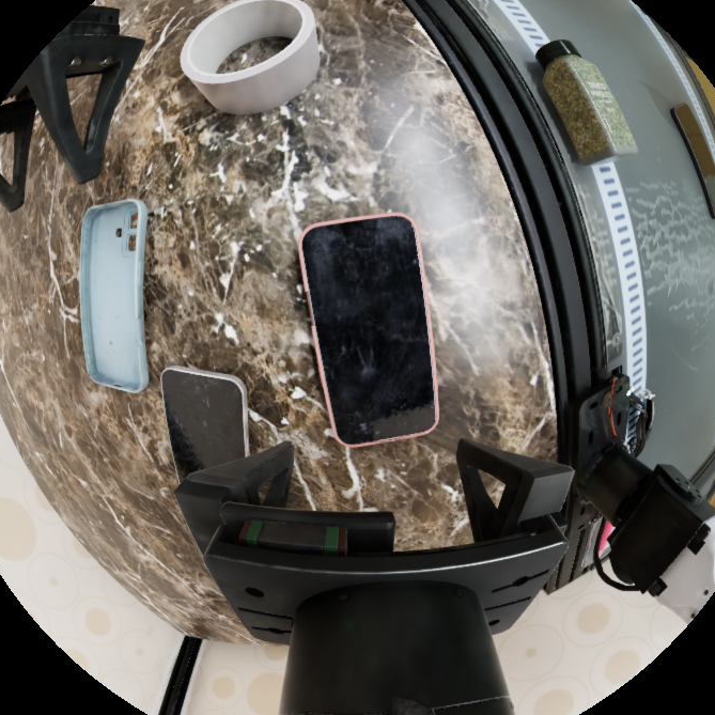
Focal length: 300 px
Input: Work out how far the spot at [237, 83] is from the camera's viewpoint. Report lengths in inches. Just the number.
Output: 4.3
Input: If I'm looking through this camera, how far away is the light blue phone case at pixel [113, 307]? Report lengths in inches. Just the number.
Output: 7.1
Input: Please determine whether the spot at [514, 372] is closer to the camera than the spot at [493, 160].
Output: no
